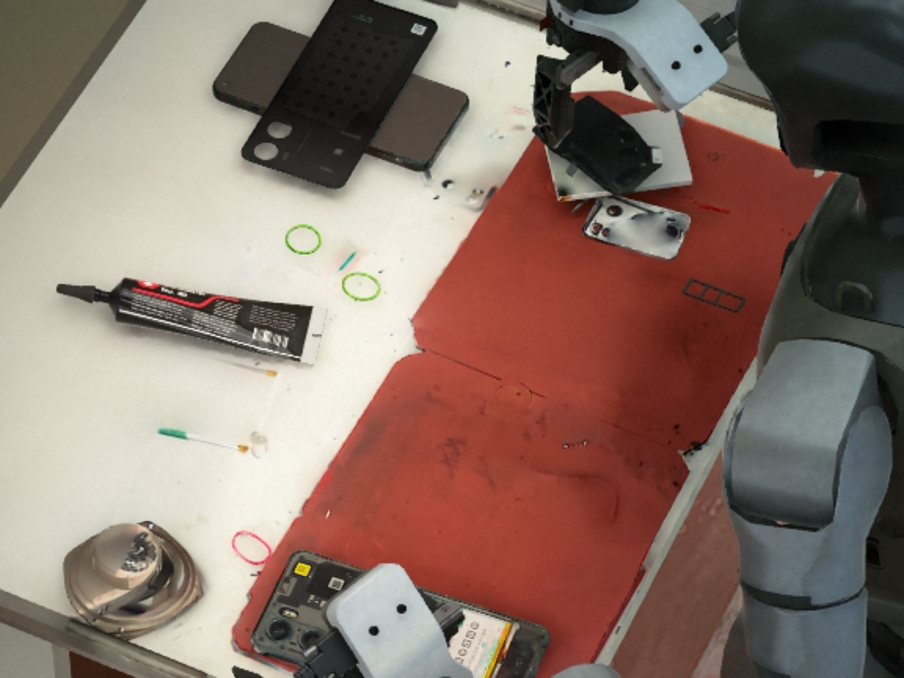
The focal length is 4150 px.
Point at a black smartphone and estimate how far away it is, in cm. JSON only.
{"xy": [421, 107], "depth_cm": 271.2}
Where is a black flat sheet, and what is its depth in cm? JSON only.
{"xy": [630, 157], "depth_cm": 265.6}
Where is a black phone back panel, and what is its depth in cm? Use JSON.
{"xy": [341, 88], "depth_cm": 272.2}
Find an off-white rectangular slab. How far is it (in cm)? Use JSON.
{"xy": [652, 126], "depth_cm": 267.7}
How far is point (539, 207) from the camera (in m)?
2.664
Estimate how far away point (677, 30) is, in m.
2.540
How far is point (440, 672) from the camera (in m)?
2.217
